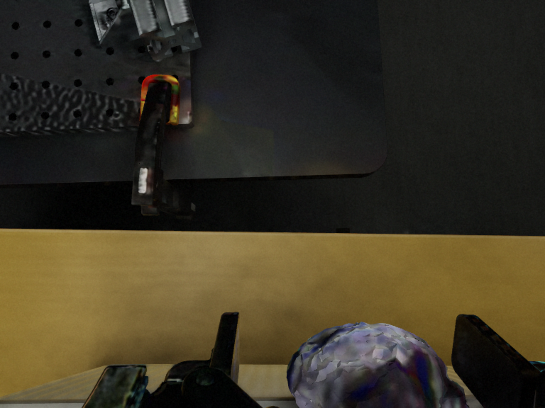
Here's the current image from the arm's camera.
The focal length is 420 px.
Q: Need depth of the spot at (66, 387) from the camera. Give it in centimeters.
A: 21.1
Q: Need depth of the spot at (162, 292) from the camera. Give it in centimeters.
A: 32.2
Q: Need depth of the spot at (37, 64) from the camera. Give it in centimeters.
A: 32.9
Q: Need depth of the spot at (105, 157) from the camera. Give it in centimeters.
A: 33.3
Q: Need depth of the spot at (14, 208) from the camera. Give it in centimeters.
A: 106.7
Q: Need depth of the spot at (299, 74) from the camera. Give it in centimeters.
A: 34.4
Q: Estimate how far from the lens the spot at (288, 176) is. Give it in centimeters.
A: 33.5
